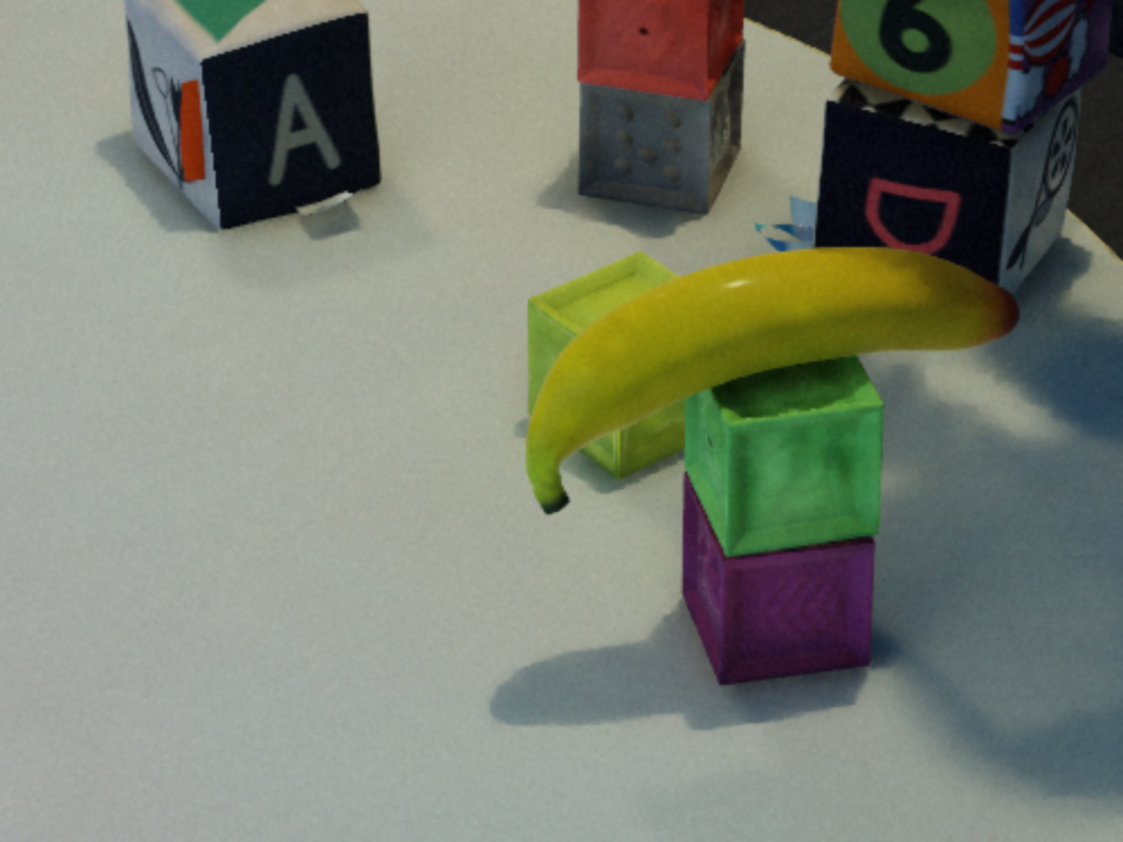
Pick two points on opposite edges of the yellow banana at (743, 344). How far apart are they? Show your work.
Physical size ~ 15.5 cm
Endpoints: (527, 429), (954, 263)
Size in the image = sqrt((954 - 527)**2 + (429 - 263)**2) = 458 px
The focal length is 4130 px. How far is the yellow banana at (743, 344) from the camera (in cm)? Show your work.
Distance from the camera = focal length * physical size / size in the image = 4130 * 15.5 / 458 = 139.8 cm
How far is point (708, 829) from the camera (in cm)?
135.1
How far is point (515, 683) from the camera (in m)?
1.417
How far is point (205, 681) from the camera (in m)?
1.421
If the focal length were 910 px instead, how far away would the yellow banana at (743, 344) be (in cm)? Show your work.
Distance from the camera = focal length * physical size / size in the image = 910 * 15.5 / 458 = 30.8 cm
